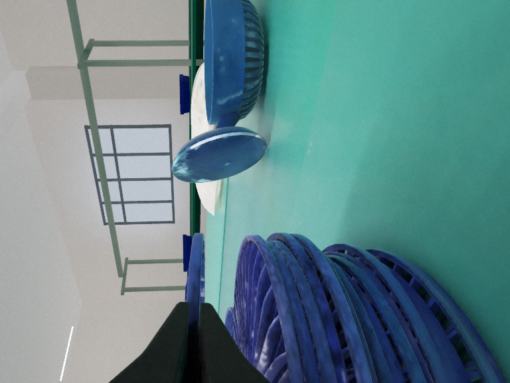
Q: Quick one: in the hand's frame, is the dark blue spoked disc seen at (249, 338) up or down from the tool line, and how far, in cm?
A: Down: 4.9 centimetres.
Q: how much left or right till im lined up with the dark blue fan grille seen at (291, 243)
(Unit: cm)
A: Right: 3.8 centimetres.
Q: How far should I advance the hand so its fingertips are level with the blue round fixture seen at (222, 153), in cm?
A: 29.5 centimetres.
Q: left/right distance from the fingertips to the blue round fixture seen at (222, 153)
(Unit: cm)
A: Right: 2.2 centimetres.
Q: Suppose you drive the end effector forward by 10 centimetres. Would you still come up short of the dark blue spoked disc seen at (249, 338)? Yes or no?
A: No.
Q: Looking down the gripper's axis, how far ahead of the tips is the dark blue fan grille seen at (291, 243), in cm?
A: 4.7 centimetres.
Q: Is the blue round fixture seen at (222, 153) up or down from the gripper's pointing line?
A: Down.
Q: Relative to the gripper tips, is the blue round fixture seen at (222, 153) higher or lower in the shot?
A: Higher.
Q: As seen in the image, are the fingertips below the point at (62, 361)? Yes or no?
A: No.
